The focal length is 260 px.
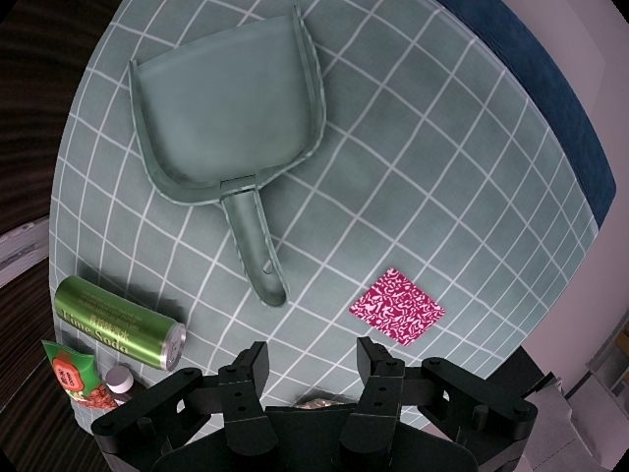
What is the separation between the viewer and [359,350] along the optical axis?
5.34 inches

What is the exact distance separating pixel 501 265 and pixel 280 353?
0.798ft

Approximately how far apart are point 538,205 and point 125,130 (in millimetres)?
388

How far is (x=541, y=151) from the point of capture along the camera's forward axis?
174 millimetres

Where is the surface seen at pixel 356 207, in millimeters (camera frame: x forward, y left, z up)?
(195, -32, 21)

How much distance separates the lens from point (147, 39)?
14.0cm

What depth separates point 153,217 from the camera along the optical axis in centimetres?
19.4

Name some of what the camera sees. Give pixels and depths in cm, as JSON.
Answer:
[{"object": "green drink can", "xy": [135, 324], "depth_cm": 18.8}, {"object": "light green dustpan", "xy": [248, 118], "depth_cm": 16.7}, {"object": "card", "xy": [402, 320], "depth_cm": 23.1}]

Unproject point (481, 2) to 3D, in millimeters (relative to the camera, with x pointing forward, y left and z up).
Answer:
(128, -145, 204)

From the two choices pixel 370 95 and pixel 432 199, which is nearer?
pixel 370 95

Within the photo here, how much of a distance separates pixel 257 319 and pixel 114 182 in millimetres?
184

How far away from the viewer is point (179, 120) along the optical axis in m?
0.17

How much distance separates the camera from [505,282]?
22.3cm

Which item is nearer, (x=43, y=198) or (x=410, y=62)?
(x=410, y=62)

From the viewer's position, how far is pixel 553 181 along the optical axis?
18.4 cm

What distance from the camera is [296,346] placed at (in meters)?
0.24

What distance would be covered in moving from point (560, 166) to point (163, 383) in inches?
13.94

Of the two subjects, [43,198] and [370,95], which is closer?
[370,95]
